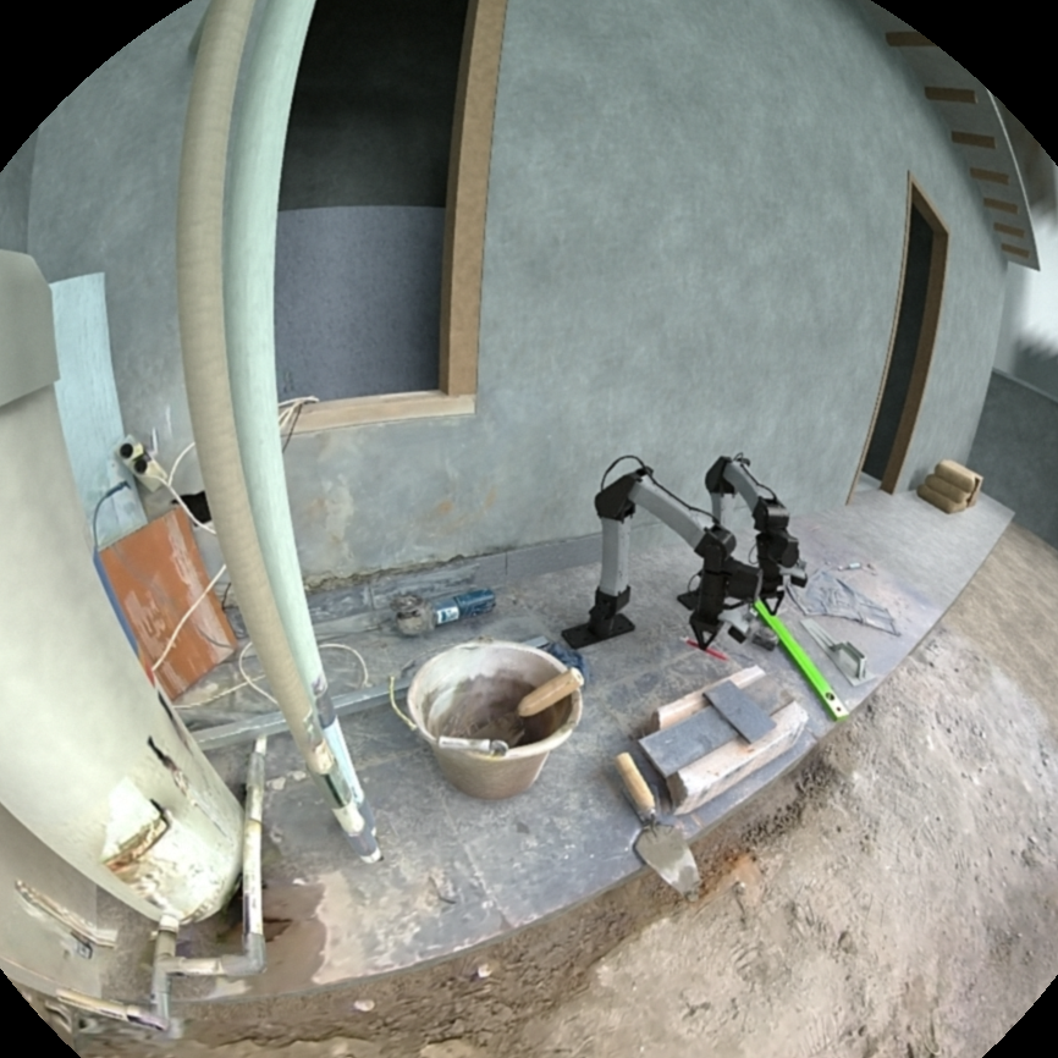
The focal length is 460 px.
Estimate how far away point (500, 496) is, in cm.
121.1
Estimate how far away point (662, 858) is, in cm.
66.2
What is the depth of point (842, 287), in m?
1.38
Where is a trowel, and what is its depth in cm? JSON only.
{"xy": [685, 880], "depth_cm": 62.1}
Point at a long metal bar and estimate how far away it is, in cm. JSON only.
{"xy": [247, 731], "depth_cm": 72.3}
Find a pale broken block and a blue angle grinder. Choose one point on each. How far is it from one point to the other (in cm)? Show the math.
Pale broken block: at (736, 759), depth: about 76.6 cm
Blue angle grinder: at (419, 616), depth: about 109.4 cm
Offset in the image plane: about 71.1 cm
Depth offset = 109.4 - 76.6 = 32.8 cm
Straight-line distance = sqrt(offset in the image plane^2 + depth offset^2) = sqrt(71.1^2 + 32.8^2) = 78.3 cm
